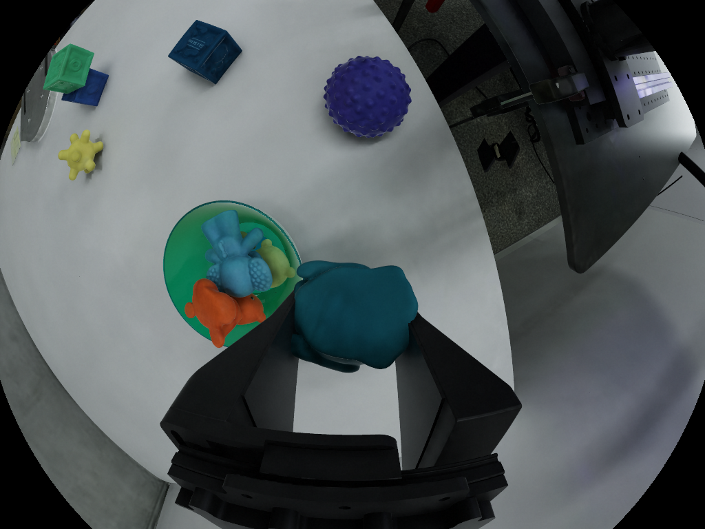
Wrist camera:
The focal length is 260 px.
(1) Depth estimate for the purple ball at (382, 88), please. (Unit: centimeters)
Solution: 17.5
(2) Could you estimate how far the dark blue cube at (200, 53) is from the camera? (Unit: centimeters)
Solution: 16.8
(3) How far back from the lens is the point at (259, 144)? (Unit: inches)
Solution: 10.1
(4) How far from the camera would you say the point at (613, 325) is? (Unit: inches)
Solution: 16.0
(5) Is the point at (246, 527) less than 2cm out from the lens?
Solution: No.
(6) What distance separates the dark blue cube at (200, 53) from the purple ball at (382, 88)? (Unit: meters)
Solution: 0.200
